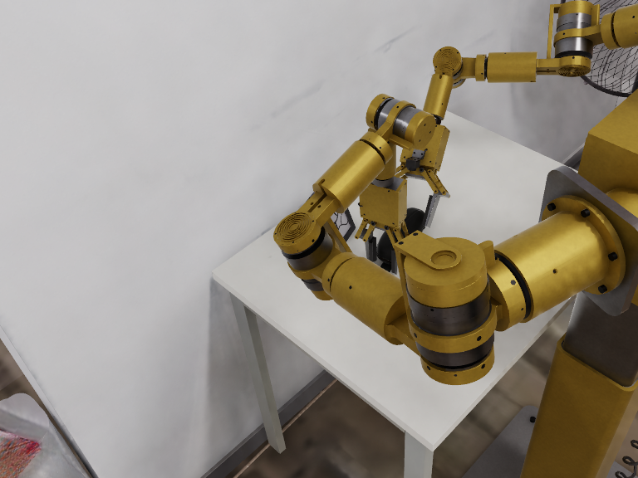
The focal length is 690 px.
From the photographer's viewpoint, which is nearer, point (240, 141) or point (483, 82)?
point (240, 141)

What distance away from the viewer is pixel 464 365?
82.0 cm

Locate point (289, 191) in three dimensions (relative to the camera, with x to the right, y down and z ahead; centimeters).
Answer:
(-6.7, -10.9, 157.3)

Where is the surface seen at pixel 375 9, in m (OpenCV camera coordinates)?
(0.124, -0.499, 1.487)

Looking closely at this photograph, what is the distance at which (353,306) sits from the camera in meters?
0.966

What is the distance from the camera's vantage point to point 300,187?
1.596 m

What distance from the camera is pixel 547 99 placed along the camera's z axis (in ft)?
7.728

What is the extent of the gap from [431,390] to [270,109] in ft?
2.099

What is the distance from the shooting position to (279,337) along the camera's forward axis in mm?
1842

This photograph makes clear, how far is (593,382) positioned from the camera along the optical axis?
4.205 feet

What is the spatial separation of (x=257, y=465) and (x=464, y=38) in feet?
4.336

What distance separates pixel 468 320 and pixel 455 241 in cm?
9.7

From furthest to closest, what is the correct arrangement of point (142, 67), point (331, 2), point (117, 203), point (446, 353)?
point (331, 2) → point (117, 203) → point (142, 67) → point (446, 353)

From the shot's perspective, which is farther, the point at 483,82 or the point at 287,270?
the point at 483,82

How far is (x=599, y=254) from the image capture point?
835 mm

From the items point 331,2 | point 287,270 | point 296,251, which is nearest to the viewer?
point 296,251

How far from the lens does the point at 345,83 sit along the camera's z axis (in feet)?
5.025

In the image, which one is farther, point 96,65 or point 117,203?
point 117,203

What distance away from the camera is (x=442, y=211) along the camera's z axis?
1.587 metres

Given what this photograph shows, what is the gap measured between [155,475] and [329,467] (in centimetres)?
49.7

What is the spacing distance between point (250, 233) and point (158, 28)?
545mm

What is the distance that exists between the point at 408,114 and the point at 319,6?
15.38 inches

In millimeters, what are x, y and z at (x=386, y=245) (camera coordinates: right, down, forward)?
(144, 13, 1452)
